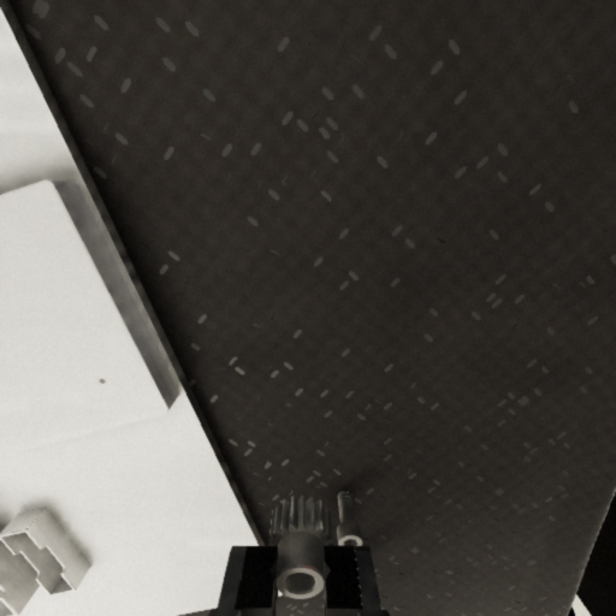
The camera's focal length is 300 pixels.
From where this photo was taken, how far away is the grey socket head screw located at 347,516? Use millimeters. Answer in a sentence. From where the picture was taken, the grey socket head screw located at 347,516 is about 167 mm away.
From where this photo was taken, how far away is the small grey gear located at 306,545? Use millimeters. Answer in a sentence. From where the picture was taken, the small grey gear located at 306,545 is about 95 mm away.
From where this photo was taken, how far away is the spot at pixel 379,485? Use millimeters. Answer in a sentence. From where the picture was taken, the spot at pixel 379,485 is about 183 mm away.
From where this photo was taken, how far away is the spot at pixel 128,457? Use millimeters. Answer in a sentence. From where the picture was taken, the spot at pixel 128,457 is about 165 mm away.
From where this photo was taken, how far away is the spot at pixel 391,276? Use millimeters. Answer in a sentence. From where the picture was taken, the spot at pixel 391,276 is about 142 mm away.
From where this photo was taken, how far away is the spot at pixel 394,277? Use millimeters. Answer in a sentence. From where the picture was taken, the spot at pixel 394,277 is about 142 mm away.
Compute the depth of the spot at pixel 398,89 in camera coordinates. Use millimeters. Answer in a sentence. The range from the camera to the spot at pixel 398,89 is 117 mm.
